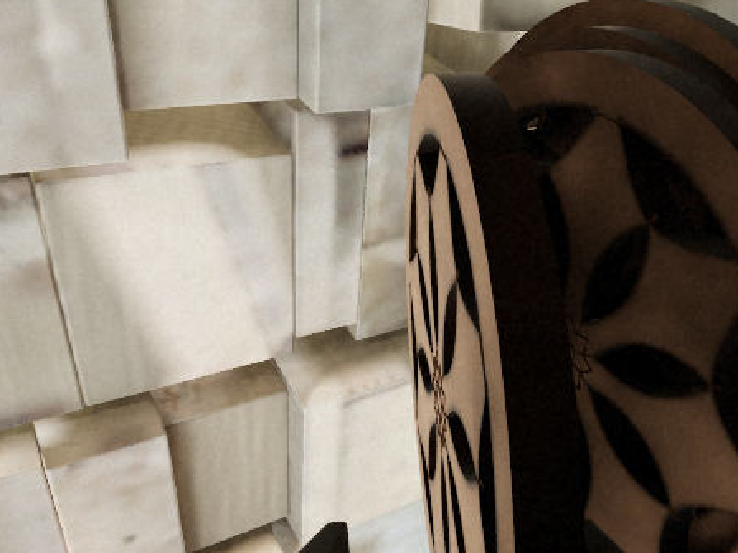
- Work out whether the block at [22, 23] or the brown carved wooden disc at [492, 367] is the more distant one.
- the block
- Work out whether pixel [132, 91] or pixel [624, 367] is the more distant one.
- pixel [132, 91]
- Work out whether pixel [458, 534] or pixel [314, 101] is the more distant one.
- pixel [314, 101]
